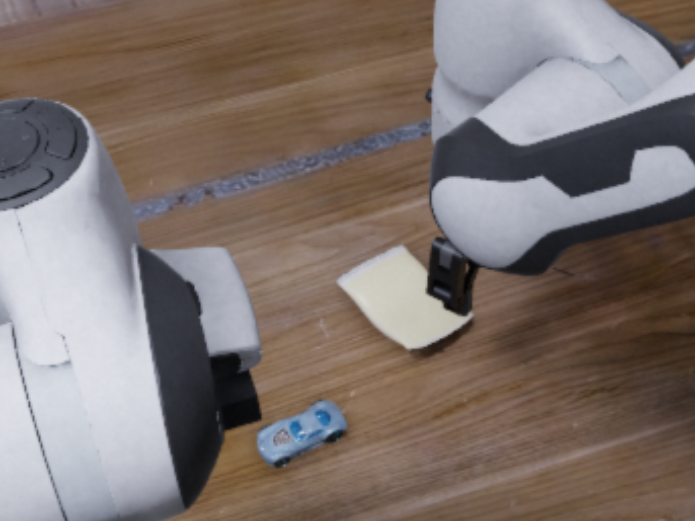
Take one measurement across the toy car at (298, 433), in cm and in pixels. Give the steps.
True size ≈ 7.5 cm
Opposite edges: (259, 453), (342, 413)
Apparent size = √((342 − 259)² + (453 − 413)²) = 92 px
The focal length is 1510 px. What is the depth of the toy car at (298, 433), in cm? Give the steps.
Distance from the camera = focal length × true size / apparent size = 1510 × 7.5 / 92 = 123.1 cm
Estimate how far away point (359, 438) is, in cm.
124.0
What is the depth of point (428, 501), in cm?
120.8
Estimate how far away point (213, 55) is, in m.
1.481
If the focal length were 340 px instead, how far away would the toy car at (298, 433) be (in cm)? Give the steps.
Distance from the camera = focal length × true size / apparent size = 340 × 7.5 / 92 = 27.7 cm
